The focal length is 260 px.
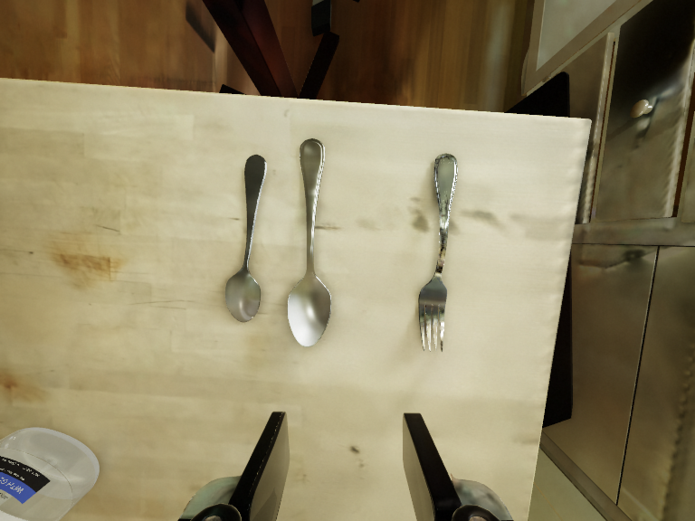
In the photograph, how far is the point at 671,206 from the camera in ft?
1.569

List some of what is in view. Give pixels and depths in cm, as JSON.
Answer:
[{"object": "spoon", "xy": [240, 293], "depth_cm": 24.2}, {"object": "silver fork", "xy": [442, 163], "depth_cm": 23.9}]

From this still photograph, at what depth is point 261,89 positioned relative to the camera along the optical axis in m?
0.711

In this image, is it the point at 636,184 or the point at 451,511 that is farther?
the point at 636,184

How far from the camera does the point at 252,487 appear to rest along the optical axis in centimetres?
6.6

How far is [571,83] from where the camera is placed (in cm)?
70.5

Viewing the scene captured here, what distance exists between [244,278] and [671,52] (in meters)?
0.857

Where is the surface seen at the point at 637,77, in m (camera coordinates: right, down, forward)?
(0.613, -0.388, 0.545)

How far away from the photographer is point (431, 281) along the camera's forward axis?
0.246 m

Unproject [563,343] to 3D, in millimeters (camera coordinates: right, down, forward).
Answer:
(564, 216, 674)

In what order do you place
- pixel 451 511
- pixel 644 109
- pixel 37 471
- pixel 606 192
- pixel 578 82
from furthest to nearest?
pixel 578 82 → pixel 606 192 → pixel 644 109 → pixel 37 471 → pixel 451 511

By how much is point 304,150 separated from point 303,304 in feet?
0.477

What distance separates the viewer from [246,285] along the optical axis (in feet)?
0.794

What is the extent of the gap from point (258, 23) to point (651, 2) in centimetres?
79.6

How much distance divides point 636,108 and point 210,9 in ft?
2.761

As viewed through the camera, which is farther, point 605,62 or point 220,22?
point 605,62

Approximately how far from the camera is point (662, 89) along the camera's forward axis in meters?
0.499

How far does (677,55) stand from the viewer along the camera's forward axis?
47.9 cm
